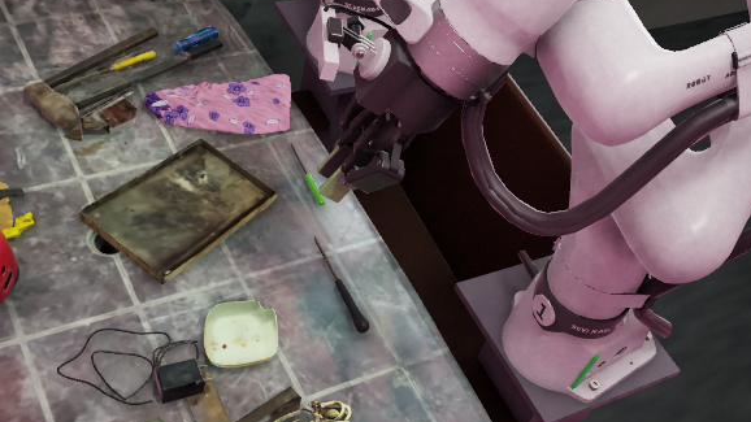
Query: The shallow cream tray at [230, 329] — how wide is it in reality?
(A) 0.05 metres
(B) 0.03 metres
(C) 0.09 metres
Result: C
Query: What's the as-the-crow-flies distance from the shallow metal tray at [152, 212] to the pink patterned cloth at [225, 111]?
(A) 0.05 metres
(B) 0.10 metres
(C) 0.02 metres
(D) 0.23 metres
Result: D
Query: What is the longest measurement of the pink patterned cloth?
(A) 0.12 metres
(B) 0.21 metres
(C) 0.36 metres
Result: B
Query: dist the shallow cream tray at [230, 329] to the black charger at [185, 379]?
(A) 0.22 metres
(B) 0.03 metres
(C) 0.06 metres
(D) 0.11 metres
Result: D
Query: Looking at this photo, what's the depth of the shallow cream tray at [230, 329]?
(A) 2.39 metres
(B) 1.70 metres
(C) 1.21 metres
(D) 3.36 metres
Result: C
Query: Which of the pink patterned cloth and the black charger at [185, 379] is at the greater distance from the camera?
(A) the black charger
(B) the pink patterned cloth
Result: B
